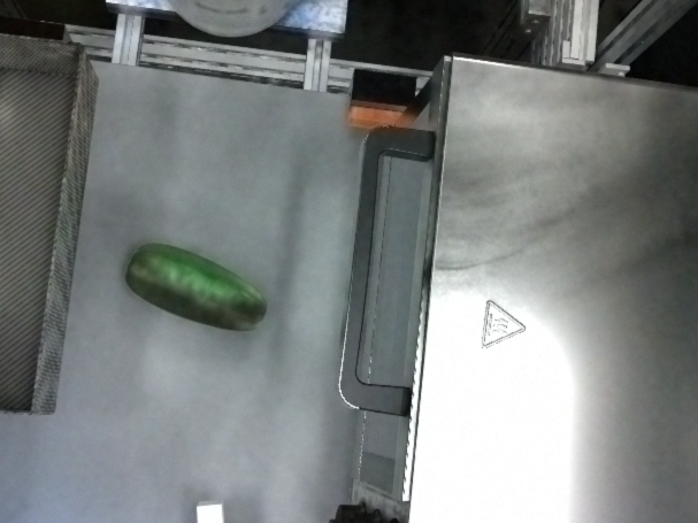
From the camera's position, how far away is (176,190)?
82.7cm

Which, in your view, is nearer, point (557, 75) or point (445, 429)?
point (445, 429)

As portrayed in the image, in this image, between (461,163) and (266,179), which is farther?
(266,179)

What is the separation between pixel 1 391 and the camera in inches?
27.44

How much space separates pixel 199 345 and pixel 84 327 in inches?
3.94

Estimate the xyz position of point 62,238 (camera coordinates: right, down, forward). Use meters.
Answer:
(-0.207, -0.017, 0.667)

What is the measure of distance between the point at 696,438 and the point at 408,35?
1.307 m

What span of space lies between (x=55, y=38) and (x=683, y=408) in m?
0.603

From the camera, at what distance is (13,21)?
2.680ft

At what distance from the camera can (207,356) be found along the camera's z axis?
807mm

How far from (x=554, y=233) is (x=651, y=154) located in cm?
9.3

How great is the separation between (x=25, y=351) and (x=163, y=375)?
13.3cm

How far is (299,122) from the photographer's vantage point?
33.43 inches

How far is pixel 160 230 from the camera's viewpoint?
2.689 ft

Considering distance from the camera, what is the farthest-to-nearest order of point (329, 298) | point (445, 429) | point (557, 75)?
1. point (329, 298)
2. point (557, 75)
3. point (445, 429)

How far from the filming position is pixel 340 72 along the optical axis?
1670mm

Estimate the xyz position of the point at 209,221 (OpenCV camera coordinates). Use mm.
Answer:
(-125, -36, 826)

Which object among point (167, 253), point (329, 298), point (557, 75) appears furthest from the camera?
point (329, 298)

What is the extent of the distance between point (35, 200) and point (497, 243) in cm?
36.2

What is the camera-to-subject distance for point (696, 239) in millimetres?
640

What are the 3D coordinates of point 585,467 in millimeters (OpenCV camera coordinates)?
(155, 135, 605)

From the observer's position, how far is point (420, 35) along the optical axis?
179.6 cm

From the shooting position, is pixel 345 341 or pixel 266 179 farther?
pixel 266 179
